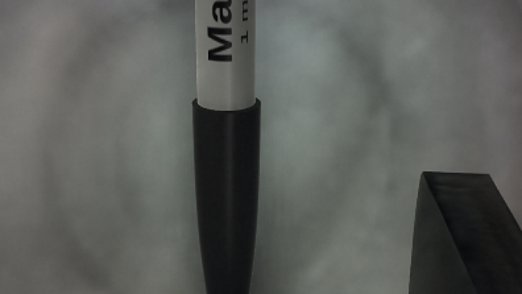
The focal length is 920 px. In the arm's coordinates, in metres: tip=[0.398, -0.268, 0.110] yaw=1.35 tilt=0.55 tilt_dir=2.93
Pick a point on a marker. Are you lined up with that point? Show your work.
Marker: at (219, 56)
Going straight down, the gripper lands at: (231, 253)
Gap right in the image ≈ -0.002 m
Gap up in the image ≈ 0.034 m
Image right, in the arm's axes = (cos(yaw), sin(yaw)) = (cos(1.35), sin(1.35)) = (0.219, 0.976)
Image up, in the arm's axes = (-sin(yaw), cos(yaw)) = (-0.976, 0.219)
Move = gap right × image right + gap up × image up = -0.002 × (0.219, 0.976) + 0.034 × (-0.976, 0.219) = (-0.034, 0.005) m
Target = tip + move = (0.398, -0.268) + (-0.034, 0.005) = (0.364, -0.263) m
Distance to move = √((-0.034)² + 0.005²) = 0.034 m
Lined up (within 0.02 m)? 0.034 ≥ 0.02, so no
